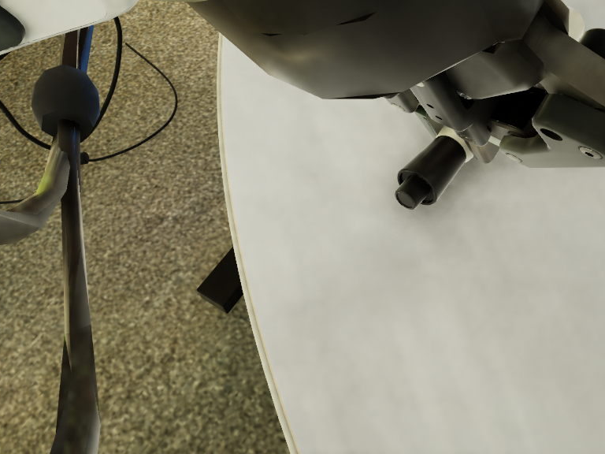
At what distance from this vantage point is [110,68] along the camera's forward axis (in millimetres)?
1514

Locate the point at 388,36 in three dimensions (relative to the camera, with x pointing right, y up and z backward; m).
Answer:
(0.015, 0.033, -0.107)

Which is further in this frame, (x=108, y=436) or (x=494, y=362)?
(x=108, y=436)

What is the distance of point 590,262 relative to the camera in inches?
8.88

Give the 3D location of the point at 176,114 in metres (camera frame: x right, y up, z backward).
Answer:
(-0.282, 0.252, -1.380)

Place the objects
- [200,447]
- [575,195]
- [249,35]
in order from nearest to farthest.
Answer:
[249,35] < [575,195] < [200,447]

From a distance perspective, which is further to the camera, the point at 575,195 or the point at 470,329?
the point at 575,195

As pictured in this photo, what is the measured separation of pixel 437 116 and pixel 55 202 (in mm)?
109

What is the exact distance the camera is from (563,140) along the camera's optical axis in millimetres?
150

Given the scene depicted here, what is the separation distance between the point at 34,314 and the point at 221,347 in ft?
1.234

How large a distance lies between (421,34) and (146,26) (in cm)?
161.4

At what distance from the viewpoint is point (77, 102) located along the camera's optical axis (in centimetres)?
16.6

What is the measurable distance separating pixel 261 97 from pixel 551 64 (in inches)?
7.24

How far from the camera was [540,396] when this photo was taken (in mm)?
202

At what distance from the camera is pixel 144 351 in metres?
1.055

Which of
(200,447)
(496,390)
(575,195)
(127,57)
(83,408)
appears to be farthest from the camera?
(127,57)

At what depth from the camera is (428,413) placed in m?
0.205

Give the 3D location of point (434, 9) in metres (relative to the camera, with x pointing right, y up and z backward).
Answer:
(0.023, 0.037, -0.105)

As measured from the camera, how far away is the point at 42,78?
0.549 ft

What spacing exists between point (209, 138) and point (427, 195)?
44.31 inches

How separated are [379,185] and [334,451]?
0.111 meters

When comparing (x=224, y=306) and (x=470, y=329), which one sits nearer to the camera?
(x=470, y=329)

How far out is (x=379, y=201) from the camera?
257 mm
